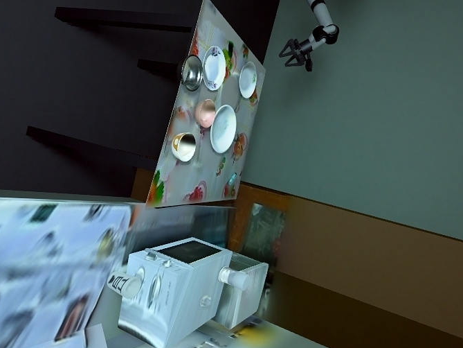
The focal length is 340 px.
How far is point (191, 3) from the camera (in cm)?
230.8
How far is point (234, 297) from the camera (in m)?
1.546
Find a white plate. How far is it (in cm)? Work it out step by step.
Position in the image: (217, 59)
Opposite edges: (213, 46), (213, 89)
Apparent span = 89 - 46 = 43 px
Actual span ~ 15.9 cm
Distance from the camera = focal length * actual span / apparent span = 340 * 15.9 / 43 = 125.7 cm
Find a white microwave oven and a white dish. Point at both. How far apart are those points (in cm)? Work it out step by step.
White microwave oven: pixel (172, 311), depth ~ 115.9 cm
White dish: pixel (225, 116), depth ~ 152.9 cm
Gap in the image plane ~ 76.8 cm
Depth gap = 152.9 - 115.9 = 37.0 cm
Distance = sqrt(gap in the image plane**2 + depth gap**2) = sqrt(76.8**2 + 37.0**2) = 85.2 cm
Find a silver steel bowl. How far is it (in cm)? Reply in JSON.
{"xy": [193, 68], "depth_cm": 123.4}
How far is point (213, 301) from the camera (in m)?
1.433
